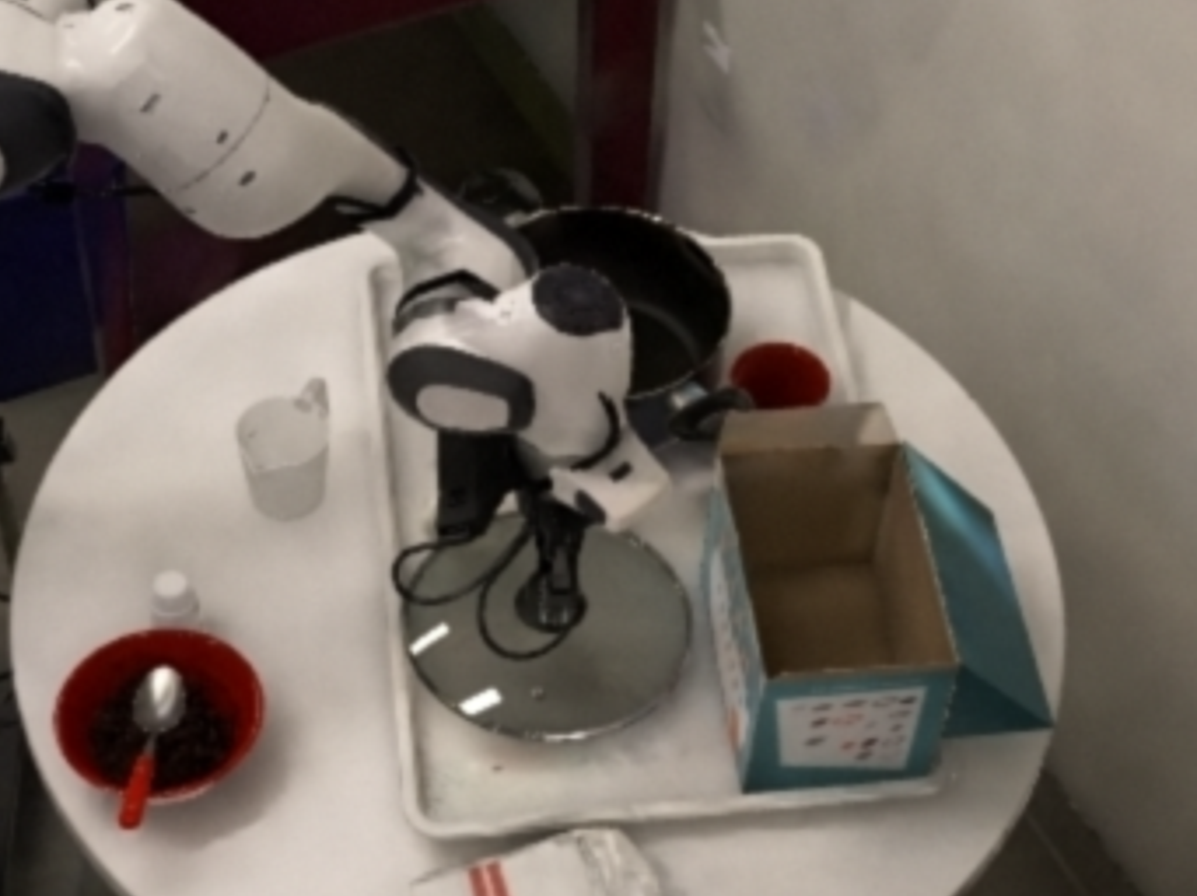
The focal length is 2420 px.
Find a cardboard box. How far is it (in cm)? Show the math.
Location: (852, 505)
Edge pixels: (707, 617), (1007, 563)
Size in pixels = sqrt((1007 - 707)^2 + (617 - 563)^2) = 305 px
True size ≈ 26.0 cm
Distance = focal length * true size / size in pixels = 2420 * 26.0 / 305 = 206.3 cm
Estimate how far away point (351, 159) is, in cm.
173.1
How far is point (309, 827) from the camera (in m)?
1.934
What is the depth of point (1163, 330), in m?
2.302
